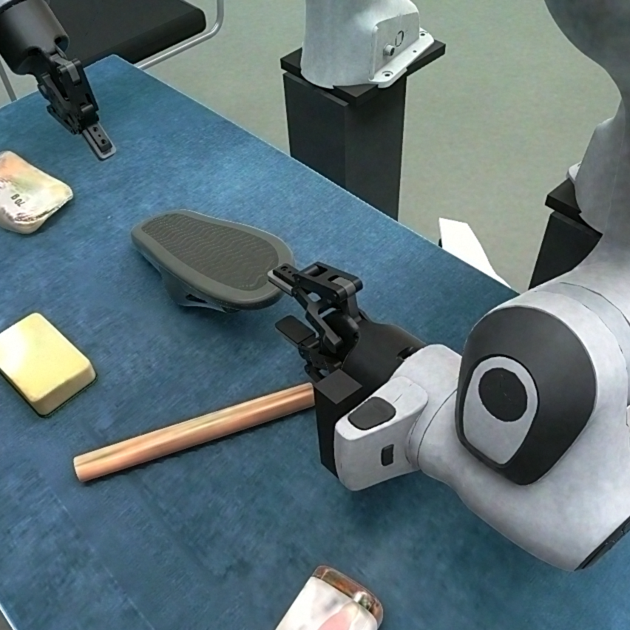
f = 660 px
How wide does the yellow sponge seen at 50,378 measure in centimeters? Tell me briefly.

Something like 7.3 cm.

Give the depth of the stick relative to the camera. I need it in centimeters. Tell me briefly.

62.7 cm or so.

